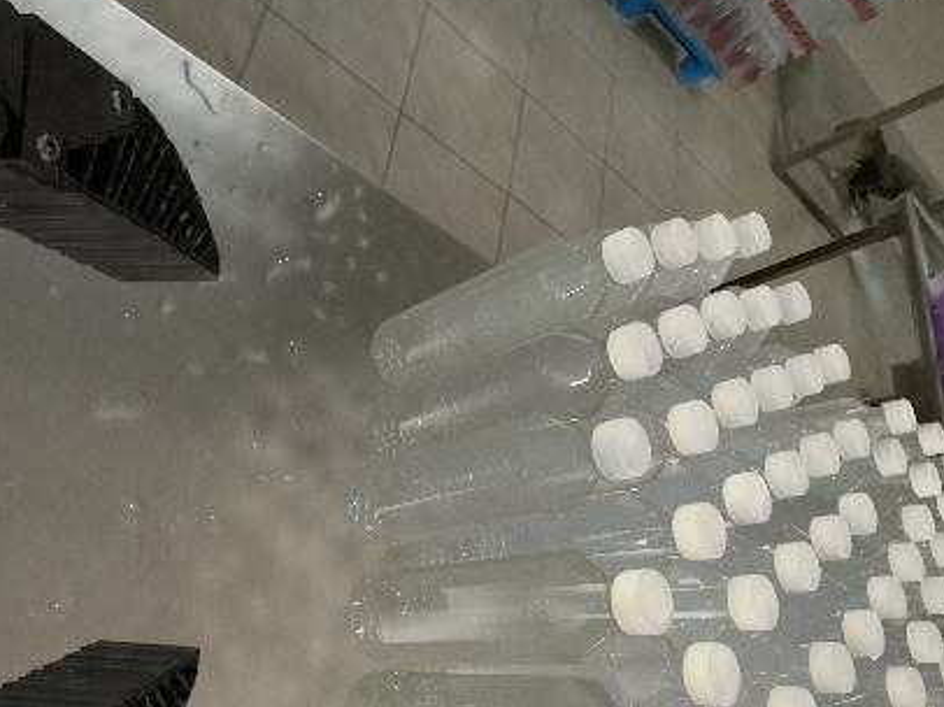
Q: For alignment with the clear water bottle near (540, 484), how should the TCP move across and up or down in its own frame in cm?
A: Right 8.4cm; down 1.4cm.
Q: Which way to the point at (789, 463) from the tool tip, left or right?
A: Right.
Q: How far does the point at (696, 229) sit to either side of the jaws in cm?
A: Right 18.6cm.
